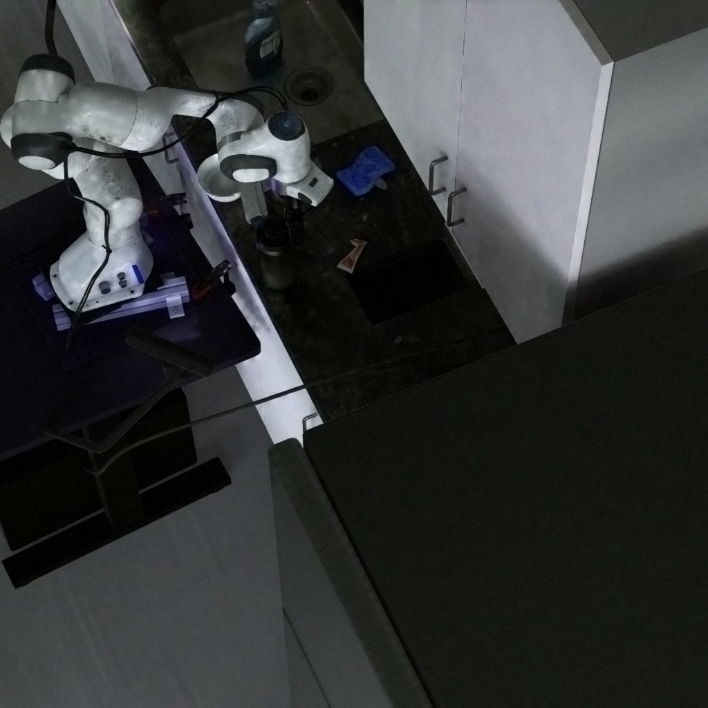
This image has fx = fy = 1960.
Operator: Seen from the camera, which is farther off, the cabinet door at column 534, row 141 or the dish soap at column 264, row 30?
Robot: The dish soap
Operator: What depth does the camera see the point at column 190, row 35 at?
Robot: Approximately 4.67 m
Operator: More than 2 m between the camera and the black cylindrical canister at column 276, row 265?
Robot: Yes
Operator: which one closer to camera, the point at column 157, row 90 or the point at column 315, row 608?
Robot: The point at column 315, row 608
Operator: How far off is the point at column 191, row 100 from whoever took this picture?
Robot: Approximately 3.74 m
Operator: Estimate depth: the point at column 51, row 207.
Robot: Approximately 4.40 m
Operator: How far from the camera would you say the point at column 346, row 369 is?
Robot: Approximately 4.04 m
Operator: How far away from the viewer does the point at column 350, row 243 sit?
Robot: Approximately 4.20 m
